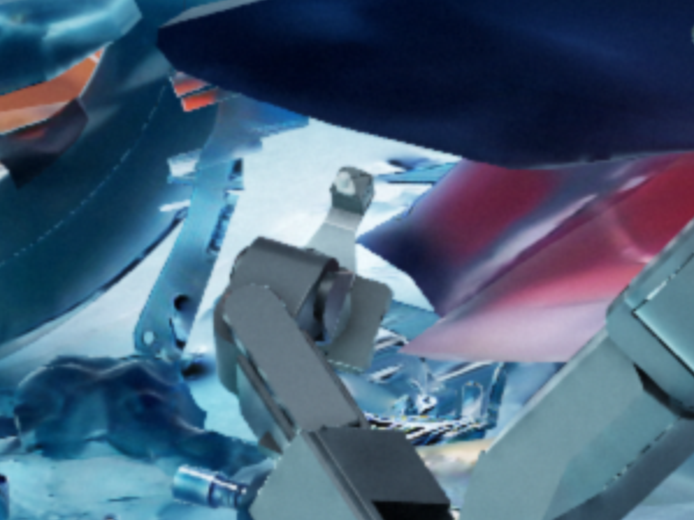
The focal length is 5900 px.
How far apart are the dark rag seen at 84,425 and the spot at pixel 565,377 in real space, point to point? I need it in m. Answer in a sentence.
From the dark rag seen at 84,425 to the spot at pixel 565,377 it is 0.61 meters.

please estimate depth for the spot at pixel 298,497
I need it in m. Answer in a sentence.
The camera is separated from the spot at pixel 298,497 by 4.02 meters.

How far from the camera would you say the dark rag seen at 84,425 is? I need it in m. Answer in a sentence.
In camera coordinates, the dark rag seen at 84,425 has a depth of 4.36 meters.

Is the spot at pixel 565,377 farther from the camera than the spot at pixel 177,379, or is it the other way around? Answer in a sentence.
Comparing how far the spot at pixel 565,377 and the spot at pixel 177,379 are from the camera, the farther is the spot at pixel 177,379.

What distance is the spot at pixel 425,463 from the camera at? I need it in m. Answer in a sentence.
The depth of the spot at pixel 425,463 is 4.24 meters.

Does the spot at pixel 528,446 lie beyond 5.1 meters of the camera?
Nope.

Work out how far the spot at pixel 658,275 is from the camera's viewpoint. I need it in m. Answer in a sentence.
The spot at pixel 658,275 is at a depth of 3.74 meters.

